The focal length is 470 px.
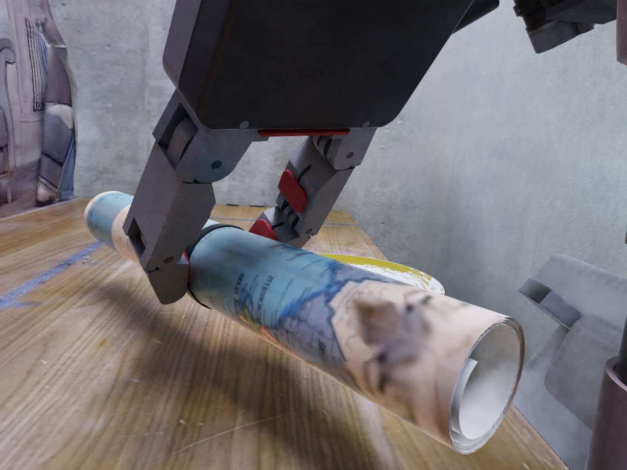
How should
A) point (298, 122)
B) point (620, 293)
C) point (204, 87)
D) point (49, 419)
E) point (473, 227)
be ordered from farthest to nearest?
point (473, 227), point (620, 293), point (49, 419), point (298, 122), point (204, 87)

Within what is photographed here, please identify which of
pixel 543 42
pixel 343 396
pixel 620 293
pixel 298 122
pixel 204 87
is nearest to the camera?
pixel 204 87

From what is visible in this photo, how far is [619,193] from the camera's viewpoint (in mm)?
1342

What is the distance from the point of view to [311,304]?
0.236 metres

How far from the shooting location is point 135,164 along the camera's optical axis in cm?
125.9

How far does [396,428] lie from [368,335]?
13.8 cm

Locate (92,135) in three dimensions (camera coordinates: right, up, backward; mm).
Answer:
(-586, 263, -1239)

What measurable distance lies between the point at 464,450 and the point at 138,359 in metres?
0.282

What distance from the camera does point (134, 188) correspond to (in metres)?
1.272

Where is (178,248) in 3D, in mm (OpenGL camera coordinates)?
(-81, -8, -280)

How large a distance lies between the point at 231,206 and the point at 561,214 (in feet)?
3.082

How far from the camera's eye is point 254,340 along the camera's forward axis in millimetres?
435

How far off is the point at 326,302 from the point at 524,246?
1282 millimetres

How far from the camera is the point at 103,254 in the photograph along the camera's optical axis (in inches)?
27.49

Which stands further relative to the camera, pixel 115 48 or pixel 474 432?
pixel 115 48

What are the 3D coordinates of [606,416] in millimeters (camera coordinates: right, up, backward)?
(294, -183, -470)

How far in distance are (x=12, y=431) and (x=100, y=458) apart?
0.065m

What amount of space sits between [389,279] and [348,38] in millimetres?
118

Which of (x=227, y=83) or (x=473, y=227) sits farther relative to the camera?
(x=473, y=227)

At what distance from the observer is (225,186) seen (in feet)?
4.207

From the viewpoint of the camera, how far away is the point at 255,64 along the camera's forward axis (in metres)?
0.201

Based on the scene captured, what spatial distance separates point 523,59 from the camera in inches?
49.44
